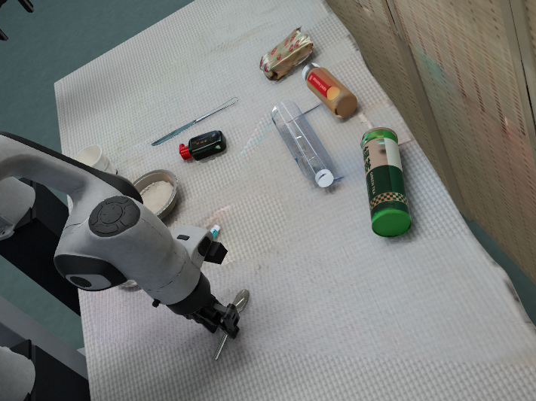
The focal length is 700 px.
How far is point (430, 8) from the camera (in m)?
1.27
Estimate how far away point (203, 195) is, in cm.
143.0
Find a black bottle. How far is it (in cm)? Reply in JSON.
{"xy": [211, 144], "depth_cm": 146.4}
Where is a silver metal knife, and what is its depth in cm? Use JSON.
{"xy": [174, 132], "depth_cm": 158.8}
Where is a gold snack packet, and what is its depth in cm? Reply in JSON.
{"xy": [293, 46], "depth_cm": 153.4}
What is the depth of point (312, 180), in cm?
133.1
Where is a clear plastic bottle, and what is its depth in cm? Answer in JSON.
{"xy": [295, 133], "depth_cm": 133.9}
